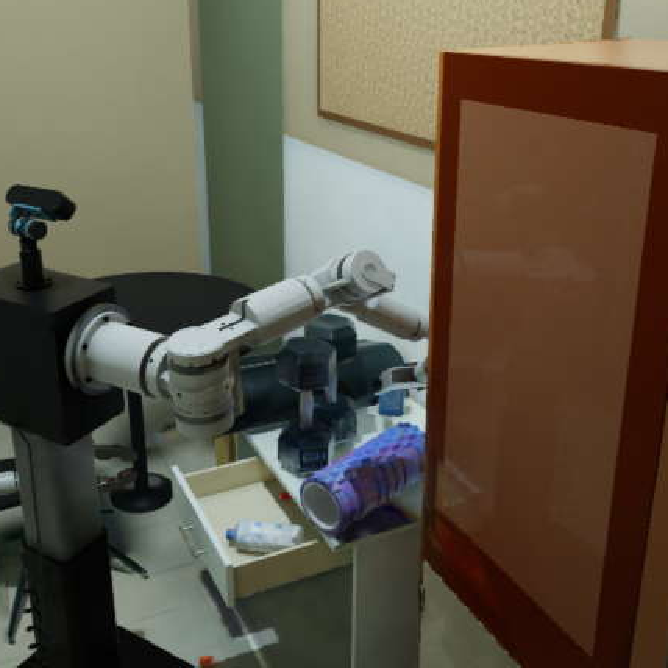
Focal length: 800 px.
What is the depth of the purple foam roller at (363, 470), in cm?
177.0
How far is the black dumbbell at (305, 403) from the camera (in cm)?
195.1
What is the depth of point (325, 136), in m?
2.610
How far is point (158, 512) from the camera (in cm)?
312.4
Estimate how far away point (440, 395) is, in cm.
143.0
